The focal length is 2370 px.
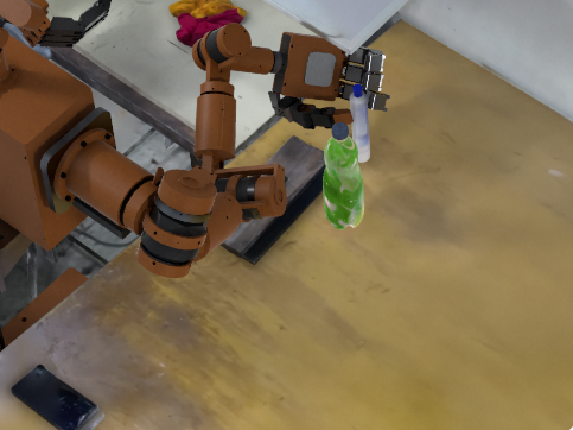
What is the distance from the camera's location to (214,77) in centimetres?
431.2

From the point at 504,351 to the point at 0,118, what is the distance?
1.004 m

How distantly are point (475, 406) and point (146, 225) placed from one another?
0.712 m

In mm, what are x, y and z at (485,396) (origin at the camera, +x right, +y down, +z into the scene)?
(353, 321, 4203)

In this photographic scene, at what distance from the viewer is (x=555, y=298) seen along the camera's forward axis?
4.325 m

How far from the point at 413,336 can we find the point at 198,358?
390 mm

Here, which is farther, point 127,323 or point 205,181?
point 127,323

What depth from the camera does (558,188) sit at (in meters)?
4.481

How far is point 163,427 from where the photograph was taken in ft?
13.777

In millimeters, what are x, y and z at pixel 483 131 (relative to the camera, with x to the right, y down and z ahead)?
(380, -161, 4576)

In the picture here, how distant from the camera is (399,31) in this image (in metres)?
4.746

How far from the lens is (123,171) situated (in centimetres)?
393.7

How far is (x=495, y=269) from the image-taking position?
14.347 feet

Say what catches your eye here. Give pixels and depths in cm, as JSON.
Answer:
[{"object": "green plastic bottle", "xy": [341, 155], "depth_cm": 427.8}, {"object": "black rectangular slab", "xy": [49, 387], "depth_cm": 424.7}, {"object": "yellow cloth", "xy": [214, 8], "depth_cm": 479.6}]

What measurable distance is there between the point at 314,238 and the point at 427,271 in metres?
0.225

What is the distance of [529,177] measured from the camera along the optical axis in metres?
4.500

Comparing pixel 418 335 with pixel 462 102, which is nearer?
pixel 418 335

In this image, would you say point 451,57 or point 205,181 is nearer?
point 205,181
